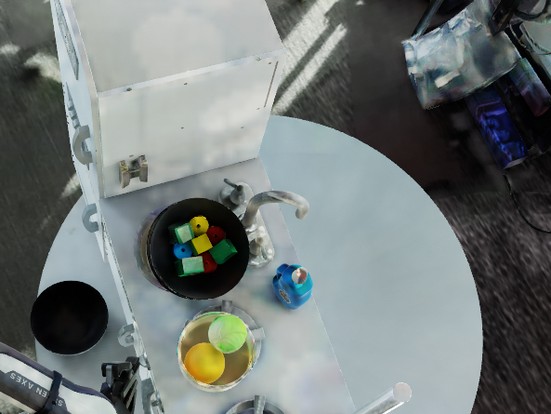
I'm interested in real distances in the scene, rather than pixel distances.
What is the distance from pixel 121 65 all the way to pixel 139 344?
1.931 feet

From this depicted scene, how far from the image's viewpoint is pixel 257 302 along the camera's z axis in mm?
1598

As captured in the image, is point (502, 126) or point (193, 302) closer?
point (193, 302)

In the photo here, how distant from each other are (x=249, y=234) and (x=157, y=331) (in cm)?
23.1

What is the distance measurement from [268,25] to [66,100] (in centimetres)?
54.7

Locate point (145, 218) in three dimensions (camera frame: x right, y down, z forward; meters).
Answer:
(-0.228, 0.020, 1.622)

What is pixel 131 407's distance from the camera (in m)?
1.550

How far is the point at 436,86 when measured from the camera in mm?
3189

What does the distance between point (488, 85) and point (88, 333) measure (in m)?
1.708

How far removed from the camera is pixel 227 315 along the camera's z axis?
146.6 cm

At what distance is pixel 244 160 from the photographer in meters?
1.689

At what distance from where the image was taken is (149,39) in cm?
132.3

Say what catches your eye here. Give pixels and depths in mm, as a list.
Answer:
- dark blue box (492,125): 3095 mm
- toy cabbage (230,338): 1444 mm
- black bowl (162,260): 1553 mm

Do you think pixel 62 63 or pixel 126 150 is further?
pixel 62 63

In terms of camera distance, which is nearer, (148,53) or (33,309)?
(148,53)

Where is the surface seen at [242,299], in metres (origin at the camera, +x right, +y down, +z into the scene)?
(-0.056, 0.159, 1.597)

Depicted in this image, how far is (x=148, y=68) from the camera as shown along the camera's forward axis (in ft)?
4.287

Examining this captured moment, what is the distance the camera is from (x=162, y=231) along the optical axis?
5.105 ft
